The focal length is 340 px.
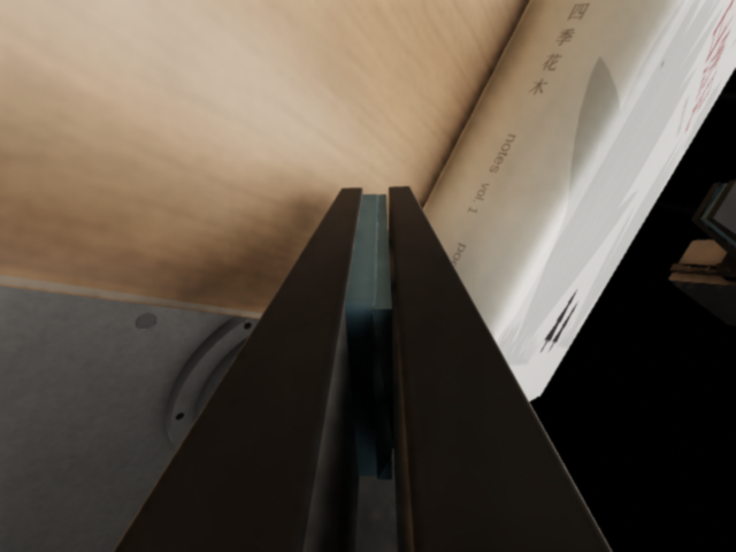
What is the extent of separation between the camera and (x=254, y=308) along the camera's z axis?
7.8 centimetres

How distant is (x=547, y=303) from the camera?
0.355 ft

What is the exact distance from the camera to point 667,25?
77mm

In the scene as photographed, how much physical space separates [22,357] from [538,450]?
275 mm

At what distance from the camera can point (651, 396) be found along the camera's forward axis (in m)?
1.02

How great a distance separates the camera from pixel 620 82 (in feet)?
0.26

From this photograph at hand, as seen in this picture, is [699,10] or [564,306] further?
[564,306]

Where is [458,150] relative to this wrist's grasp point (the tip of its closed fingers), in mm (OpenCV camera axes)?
(24, -33, 27)

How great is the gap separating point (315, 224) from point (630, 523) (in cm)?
139.4

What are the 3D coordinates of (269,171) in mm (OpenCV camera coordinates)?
(-19, -20, 66)

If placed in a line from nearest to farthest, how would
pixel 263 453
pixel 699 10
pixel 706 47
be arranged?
pixel 263 453 → pixel 699 10 → pixel 706 47

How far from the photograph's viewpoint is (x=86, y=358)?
22.1cm

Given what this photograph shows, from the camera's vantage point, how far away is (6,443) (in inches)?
8.24

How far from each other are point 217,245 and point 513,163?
7.3cm

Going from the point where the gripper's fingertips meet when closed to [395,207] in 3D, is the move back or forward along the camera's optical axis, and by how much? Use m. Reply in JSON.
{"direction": "back", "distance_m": 0.018}

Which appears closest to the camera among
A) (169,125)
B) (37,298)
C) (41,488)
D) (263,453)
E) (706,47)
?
(263,453)

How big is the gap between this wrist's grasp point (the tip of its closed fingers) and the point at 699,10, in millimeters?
105

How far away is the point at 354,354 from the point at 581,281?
126 mm

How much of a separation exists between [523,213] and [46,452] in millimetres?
319

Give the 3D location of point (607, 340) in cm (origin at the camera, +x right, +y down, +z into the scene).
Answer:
(76.5, 20.7, 109.6)

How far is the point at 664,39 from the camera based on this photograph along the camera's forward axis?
0.08 meters

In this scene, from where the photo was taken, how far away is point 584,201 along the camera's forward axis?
3.51 inches

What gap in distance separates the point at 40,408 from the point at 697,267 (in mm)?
503

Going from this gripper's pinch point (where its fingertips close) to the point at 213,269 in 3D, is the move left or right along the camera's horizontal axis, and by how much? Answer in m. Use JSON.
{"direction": "left", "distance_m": 0.032}

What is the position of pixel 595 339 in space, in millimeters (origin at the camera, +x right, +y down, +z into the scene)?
(738, 207, 1115)

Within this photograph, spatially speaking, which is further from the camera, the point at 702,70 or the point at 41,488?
the point at 41,488
